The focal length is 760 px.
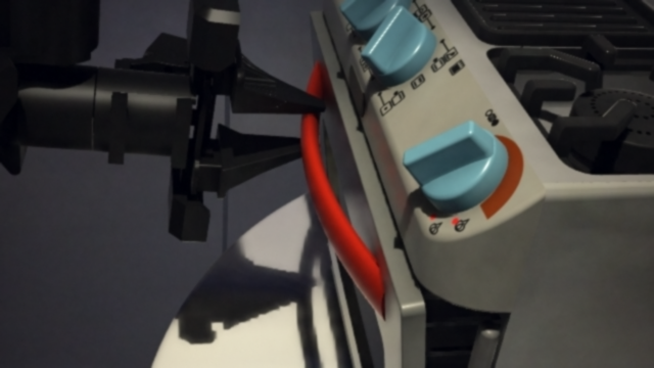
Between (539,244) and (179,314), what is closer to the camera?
(539,244)

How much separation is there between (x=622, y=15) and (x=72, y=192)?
1.10 metres

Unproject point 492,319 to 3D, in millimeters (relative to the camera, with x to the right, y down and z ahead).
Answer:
(124, 102, 571)

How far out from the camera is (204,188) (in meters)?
0.54

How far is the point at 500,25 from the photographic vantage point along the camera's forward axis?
0.43 m

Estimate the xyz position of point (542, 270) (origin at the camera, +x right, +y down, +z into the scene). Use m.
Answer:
(0.092, 0.037, 0.325)

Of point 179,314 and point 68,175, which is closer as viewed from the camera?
point 179,314

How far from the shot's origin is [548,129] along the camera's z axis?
0.41 m

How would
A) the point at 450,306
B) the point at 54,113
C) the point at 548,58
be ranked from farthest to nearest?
the point at 450,306 > the point at 54,113 > the point at 548,58

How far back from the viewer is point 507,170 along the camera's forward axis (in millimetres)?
323

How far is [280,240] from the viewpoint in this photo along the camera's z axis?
837mm

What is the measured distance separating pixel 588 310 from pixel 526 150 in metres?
0.08

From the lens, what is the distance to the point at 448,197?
323mm

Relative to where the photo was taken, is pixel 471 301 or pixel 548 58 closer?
pixel 471 301

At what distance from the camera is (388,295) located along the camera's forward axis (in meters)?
0.38

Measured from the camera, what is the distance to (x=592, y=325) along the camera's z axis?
1.150 ft

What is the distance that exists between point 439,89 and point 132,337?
1.32 metres

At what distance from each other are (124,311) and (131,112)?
1.12 metres

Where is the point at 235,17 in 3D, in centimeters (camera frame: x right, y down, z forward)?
(-5.5, -10.1, 46.0)

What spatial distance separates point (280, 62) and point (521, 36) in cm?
88.3

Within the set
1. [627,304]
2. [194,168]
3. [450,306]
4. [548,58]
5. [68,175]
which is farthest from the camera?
[68,175]

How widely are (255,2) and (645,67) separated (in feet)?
2.82

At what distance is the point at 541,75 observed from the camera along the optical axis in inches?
16.42
